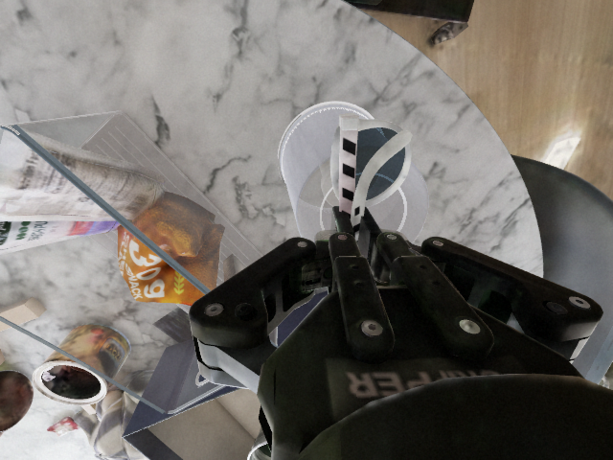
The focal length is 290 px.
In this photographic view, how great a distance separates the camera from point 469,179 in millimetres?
323

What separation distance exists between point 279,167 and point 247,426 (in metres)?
0.486

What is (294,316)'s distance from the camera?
14.27 inches

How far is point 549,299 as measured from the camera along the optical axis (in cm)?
9.0

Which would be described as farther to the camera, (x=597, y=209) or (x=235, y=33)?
(x=597, y=209)

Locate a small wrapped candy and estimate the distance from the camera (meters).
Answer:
(63, 425), 0.483 meters

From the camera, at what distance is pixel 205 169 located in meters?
0.305

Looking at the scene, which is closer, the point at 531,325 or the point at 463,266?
the point at 531,325

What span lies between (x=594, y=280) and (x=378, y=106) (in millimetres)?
368

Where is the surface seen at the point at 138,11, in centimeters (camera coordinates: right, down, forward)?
(-14.2, -18.4, 24.1)

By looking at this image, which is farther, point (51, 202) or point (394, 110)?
point (394, 110)

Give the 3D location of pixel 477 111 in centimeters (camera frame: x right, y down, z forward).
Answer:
(17.3, -12.0, 29.0)

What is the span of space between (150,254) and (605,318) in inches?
21.61

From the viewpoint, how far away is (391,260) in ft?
0.365

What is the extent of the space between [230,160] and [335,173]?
17.7cm

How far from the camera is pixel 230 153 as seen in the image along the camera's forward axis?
11.75 inches

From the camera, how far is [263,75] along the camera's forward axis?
0.267m

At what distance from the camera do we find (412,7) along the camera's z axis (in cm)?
75.6
